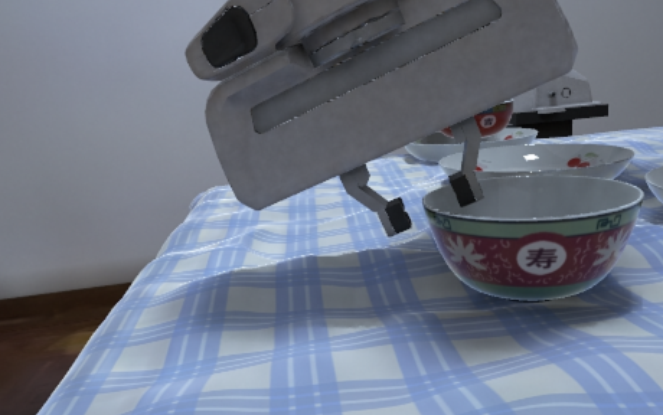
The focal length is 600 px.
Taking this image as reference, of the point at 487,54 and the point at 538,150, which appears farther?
the point at 538,150

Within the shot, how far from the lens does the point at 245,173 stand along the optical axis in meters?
0.34

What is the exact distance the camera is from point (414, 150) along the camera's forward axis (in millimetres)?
829

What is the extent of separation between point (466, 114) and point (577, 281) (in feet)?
0.34

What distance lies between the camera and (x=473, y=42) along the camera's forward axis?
30.9 centimetres

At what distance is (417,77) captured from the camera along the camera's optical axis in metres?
0.32

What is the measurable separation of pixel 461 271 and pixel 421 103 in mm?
93

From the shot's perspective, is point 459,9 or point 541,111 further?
point 541,111

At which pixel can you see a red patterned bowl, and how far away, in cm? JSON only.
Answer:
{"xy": [578, 224], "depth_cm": 28.0}

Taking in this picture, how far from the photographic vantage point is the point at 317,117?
1.080 ft

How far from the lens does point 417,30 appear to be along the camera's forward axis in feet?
1.03

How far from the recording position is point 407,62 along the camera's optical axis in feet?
1.04

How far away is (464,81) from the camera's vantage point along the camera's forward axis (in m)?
0.31

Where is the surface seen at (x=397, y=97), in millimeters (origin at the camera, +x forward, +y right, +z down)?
(321, 35, -59)

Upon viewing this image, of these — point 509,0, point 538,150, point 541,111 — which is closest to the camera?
point 509,0

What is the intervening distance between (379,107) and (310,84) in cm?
4.0

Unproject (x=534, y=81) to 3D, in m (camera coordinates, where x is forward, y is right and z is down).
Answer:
(0.309, 0.104, -0.065)
